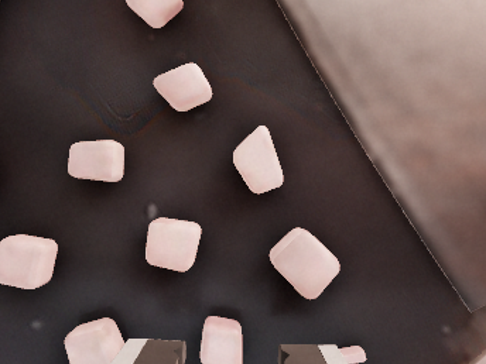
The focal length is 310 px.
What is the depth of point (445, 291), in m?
0.109
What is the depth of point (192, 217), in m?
0.110
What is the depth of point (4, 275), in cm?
9.9
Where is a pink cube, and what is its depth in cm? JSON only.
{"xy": [219, 333], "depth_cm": 9.9}
